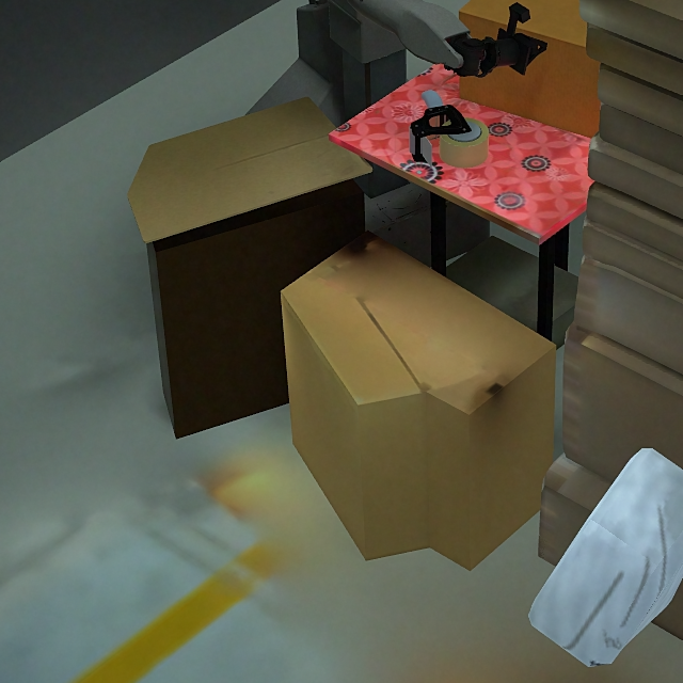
From this vantage point, how far off is the white sack seen at <632, 527>?

about 3.80 m

Camera-to-tan cardboard block seen at <386, 392> range?

about 4.43 m

Can you tell me which is farther away, point <591, 617> or point <456, 541>?

point <456, 541>

Does point <366, 346> fall at a range of less than 10 m from the camera? Answer yes or no.

yes

What distance separates point <629, 29> from the camera?

about 3.86 m

